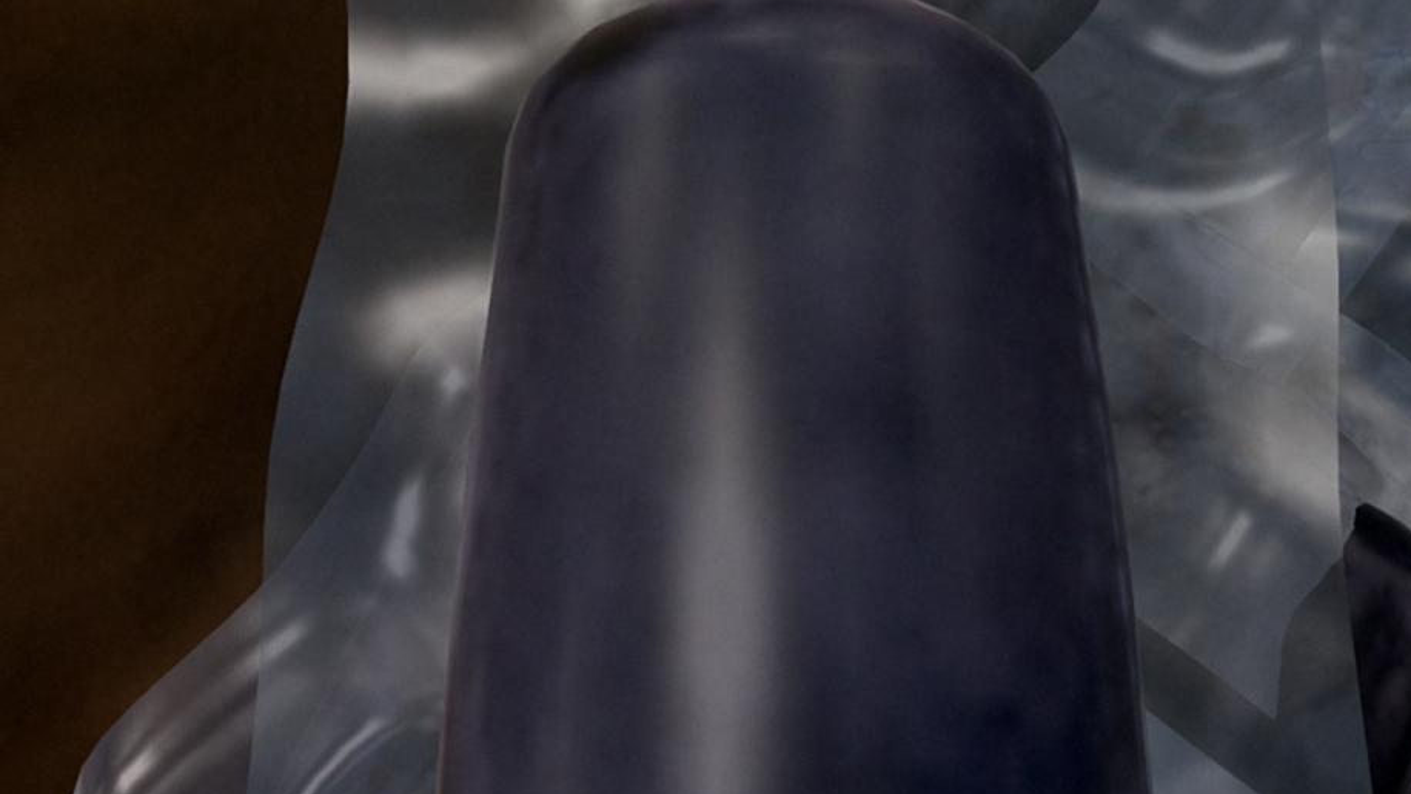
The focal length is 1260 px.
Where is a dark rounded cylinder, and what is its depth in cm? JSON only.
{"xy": [670, 224], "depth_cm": 7.4}
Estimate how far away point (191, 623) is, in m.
0.170
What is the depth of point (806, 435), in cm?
7.0
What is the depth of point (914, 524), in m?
0.070
